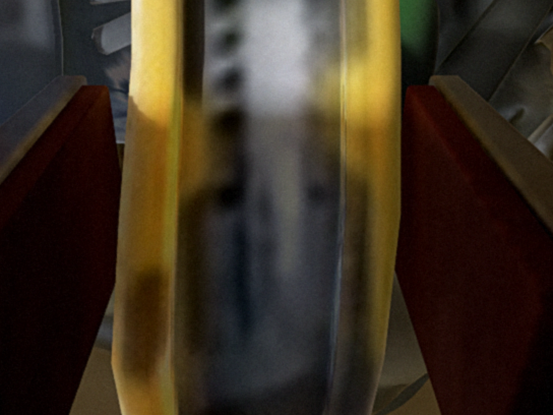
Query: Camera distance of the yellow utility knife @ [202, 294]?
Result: approx. 7.2 cm
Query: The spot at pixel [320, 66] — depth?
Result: approx. 7.4 cm
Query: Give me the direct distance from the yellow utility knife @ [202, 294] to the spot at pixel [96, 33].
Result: approx. 8.4 cm
